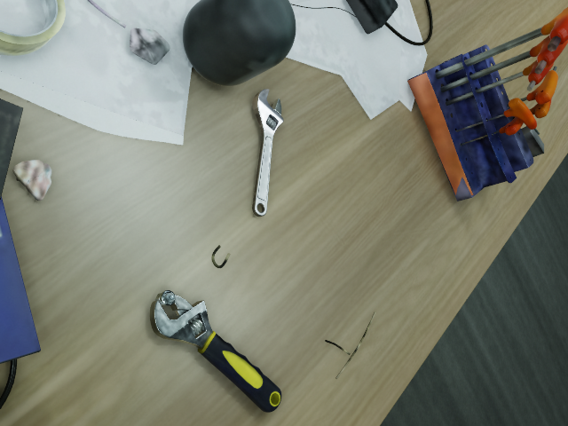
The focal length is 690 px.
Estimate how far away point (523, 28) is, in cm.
132.0
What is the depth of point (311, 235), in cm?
79.3
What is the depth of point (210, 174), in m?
0.711
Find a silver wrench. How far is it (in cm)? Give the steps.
Position in the image: (268, 119)
Edge pixels: (268, 88), (268, 203)
Size in pixels = 203 - 88 = 115 px
Real size ≈ 13.4 cm
Depth = focal length * real size / size in pixels = 690 * 13.4 / 115 = 80.4 cm
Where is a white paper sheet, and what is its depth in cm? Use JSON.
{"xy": [98, 115], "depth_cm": 63.4}
